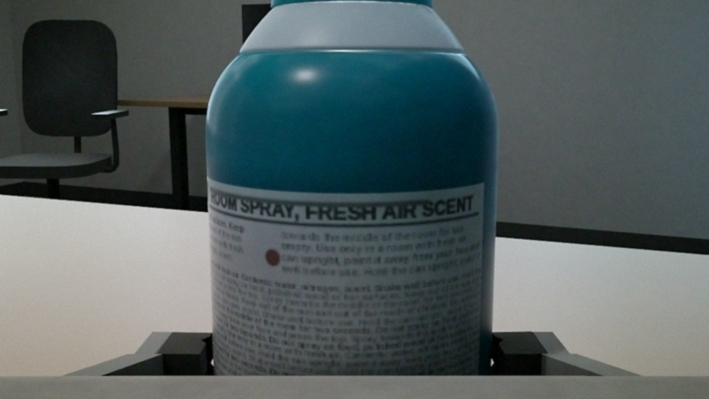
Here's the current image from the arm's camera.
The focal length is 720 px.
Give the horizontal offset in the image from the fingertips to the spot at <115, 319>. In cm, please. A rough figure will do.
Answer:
left 15
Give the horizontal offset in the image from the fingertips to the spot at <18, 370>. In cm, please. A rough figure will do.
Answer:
left 18
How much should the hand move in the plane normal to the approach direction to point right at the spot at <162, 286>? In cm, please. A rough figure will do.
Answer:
left 14, down 8
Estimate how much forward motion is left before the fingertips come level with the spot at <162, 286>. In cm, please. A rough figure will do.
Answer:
33
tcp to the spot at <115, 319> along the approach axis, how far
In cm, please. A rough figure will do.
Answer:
27
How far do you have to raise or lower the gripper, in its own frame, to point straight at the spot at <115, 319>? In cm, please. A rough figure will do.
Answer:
down 8
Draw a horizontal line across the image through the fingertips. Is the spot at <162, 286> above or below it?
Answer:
Above
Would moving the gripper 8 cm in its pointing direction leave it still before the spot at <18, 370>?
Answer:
Yes
